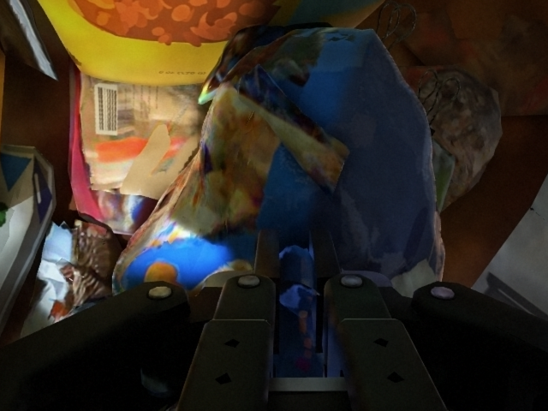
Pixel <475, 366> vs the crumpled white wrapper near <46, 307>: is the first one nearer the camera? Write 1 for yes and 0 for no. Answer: 1
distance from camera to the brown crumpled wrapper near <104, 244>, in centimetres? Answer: The brown crumpled wrapper near <104, 244> sits about 26.9 centimetres away.
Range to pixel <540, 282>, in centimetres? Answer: 13.0 centimetres or so.
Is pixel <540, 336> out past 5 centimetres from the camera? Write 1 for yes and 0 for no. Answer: 1
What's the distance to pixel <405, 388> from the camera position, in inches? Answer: Approximately 2.6 inches.
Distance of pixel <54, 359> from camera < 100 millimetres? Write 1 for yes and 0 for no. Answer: 1
